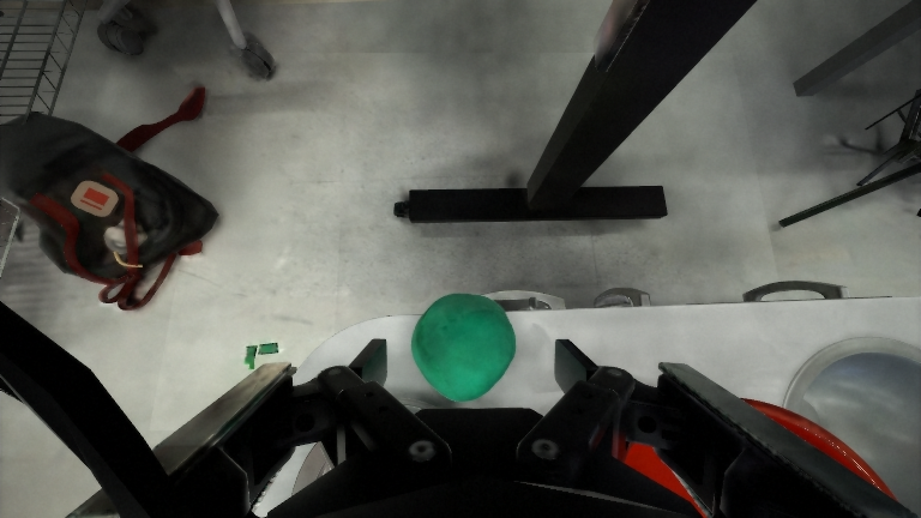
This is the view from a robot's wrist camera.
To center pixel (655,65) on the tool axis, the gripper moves 178 millimetres right and 222 millimetres up.
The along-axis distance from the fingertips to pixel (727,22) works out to 86 millimetres.
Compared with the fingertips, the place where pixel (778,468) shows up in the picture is lower.
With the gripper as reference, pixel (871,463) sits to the right.
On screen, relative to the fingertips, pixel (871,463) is lower.
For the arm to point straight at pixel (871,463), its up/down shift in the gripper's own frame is 130 millimetres down.
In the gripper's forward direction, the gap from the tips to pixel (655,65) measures 125 millimetres.
